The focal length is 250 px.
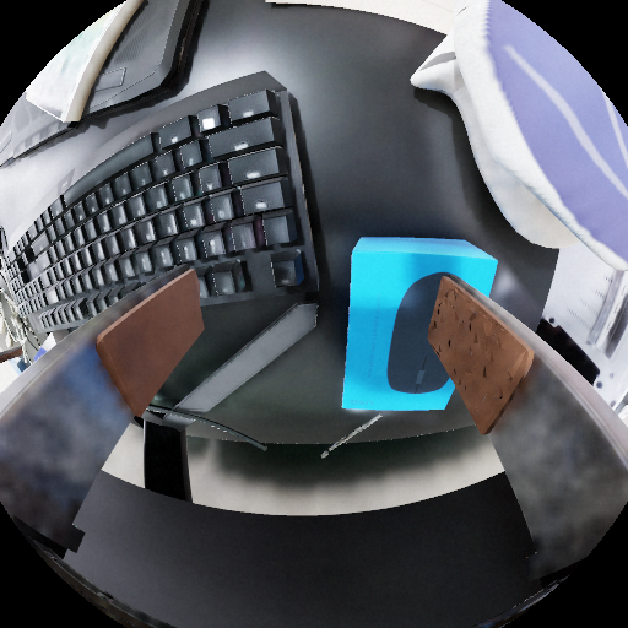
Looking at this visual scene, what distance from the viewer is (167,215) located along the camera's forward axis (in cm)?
12.8

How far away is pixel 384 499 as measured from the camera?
0.304 meters

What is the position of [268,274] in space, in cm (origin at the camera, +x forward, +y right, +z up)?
(15.9, -3.0, 2.6)

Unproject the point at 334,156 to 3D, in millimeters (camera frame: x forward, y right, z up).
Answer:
(137, 13, 99)

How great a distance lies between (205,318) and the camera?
20.7cm

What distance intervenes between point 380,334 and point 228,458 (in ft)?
1.273

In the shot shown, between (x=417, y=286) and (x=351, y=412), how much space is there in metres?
0.179

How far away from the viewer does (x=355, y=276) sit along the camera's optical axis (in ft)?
0.455

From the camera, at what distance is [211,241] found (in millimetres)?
134

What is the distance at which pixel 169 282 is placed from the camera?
0.068m

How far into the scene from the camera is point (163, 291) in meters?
0.062

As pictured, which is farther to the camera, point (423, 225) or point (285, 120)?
point (423, 225)

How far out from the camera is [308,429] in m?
0.285

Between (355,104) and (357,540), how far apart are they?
0.887 feet

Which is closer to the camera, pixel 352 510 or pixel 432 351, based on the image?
pixel 432 351

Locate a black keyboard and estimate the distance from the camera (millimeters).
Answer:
(237, 225), 130 millimeters

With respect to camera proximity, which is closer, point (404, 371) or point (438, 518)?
point (438, 518)

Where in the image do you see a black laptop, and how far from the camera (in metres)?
[137, 88], 0.090 metres

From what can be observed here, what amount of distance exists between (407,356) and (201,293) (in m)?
0.143
